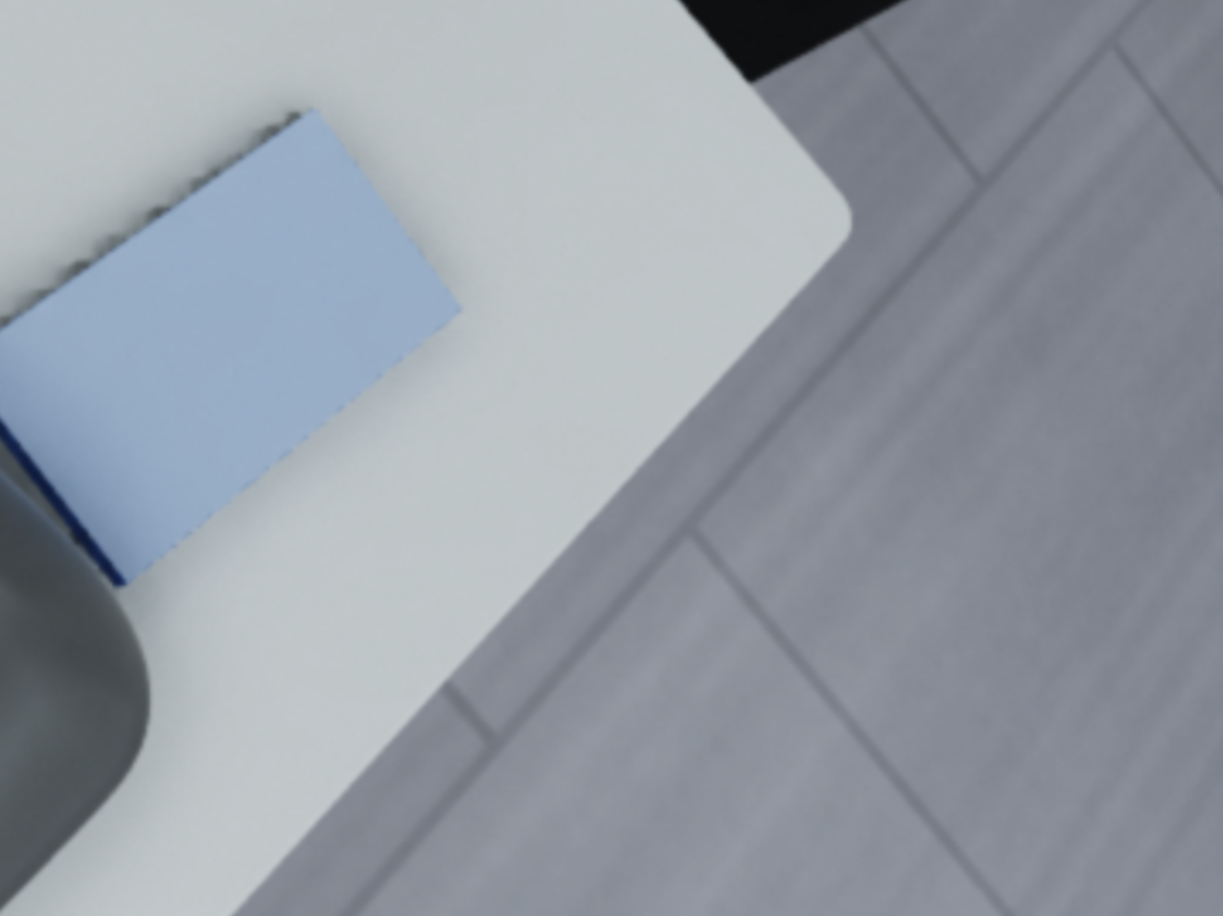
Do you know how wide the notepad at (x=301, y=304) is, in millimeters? Around 38 mm, I'd say.
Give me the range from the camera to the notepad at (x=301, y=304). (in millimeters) Maybe 318 mm.
